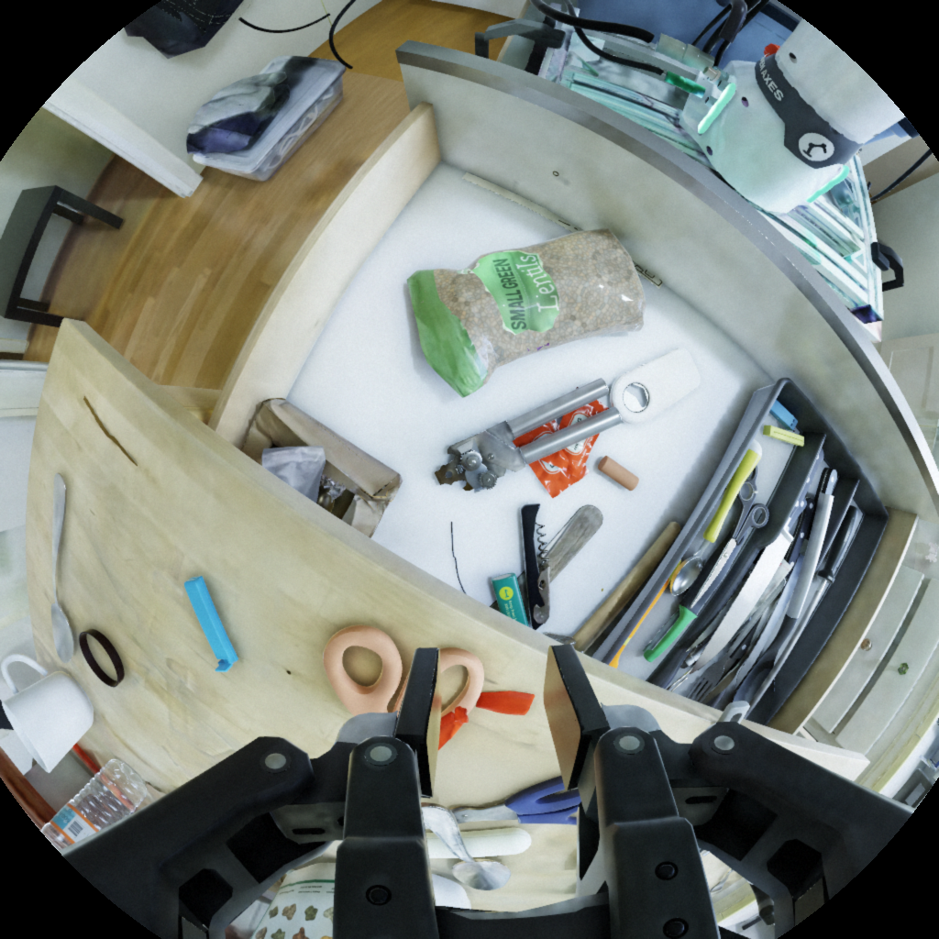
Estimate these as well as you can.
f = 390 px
Q: For a straight-on approach to the metal spoon @ 491,873, what lateral and vertical repositioning does the gripper need first?
A) right by 1.4 centimetres, then up by 32.2 centimetres B) right by 1.4 centimetres, then down by 32.2 centimetres
A: B
Q: What is the depth gap between the gripper fingertips and the food bag @ 552,297, along the approach direction only?
A) 21.7 centimetres B) 14.6 centimetres C) 32.2 centimetres D) 9.8 centimetres
A: A
Q: The food bag @ 552,297, left of the hand or right of it?
A) left B) right
A: B
Q: Which of the metal can opener @ 486,461 and the small blue bag clip @ 208,612 is closer to the fingertips?
A) the metal can opener B) the small blue bag clip
A: B
Q: hmm, point 224,667... left of my hand or right?
A) left B) right
A: A
Q: Looking at this frame, how far are the fingertips from point 79,352?
A) 33.4 centimetres B) 23.6 centimetres
A: A
Q: What would it take, sideways and vertically, for the arm to point at point 522,321?
A) right by 3.7 centimetres, then down by 15.9 centimetres B) left by 3.7 centimetres, then up by 15.9 centimetres C) left by 3.7 centimetres, then down by 15.9 centimetres D) right by 3.7 centimetres, then up by 15.9 centimetres
A: D
Q: Vertical offset of the food bag @ 552,297 w.r.t. gripper axis, tool frame.
A) up by 18.1 centimetres B) down by 18.1 centimetres
A: A
